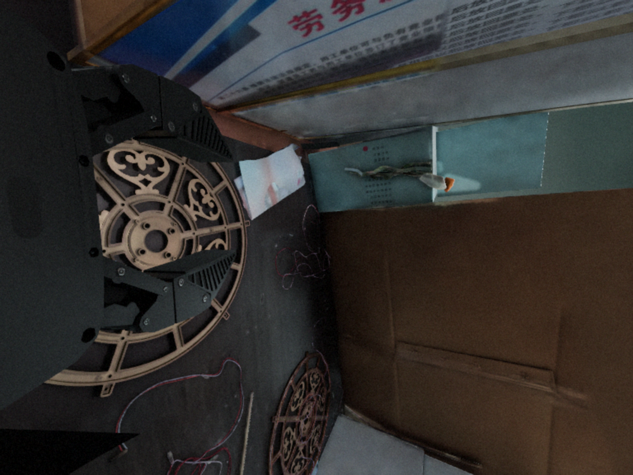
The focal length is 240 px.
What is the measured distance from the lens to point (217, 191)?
328mm

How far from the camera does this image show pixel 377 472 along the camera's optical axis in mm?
562

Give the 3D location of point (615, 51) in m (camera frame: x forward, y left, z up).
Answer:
(0.214, -0.264, 0.164)

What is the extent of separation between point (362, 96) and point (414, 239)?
292mm

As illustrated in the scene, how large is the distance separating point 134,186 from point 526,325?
0.63 meters

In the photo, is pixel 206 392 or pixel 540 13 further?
pixel 206 392

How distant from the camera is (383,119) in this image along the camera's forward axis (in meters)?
0.42

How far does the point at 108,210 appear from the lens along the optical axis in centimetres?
22.1

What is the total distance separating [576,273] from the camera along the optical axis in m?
0.38

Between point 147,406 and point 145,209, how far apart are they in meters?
0.20

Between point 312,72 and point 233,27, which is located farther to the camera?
point 312,72

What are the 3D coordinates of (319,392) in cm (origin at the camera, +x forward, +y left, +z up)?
(59.3, -0.7, -38.0)

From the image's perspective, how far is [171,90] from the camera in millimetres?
118

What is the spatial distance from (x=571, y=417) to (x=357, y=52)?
69.5 centimetres

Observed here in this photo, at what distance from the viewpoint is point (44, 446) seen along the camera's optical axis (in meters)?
0.01

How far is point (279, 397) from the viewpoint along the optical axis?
0.46 m

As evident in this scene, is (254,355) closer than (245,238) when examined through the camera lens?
No

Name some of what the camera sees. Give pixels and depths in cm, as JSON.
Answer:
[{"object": "bronze lattice disc", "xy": [137, 227], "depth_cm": 23.9}, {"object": "reddish lattice disc", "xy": [311, 408], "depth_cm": 53.9}, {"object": "framed panel", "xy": [578, 61], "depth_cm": 23.0}, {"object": "paper sheet", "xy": [271, 176], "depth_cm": 43.0}]
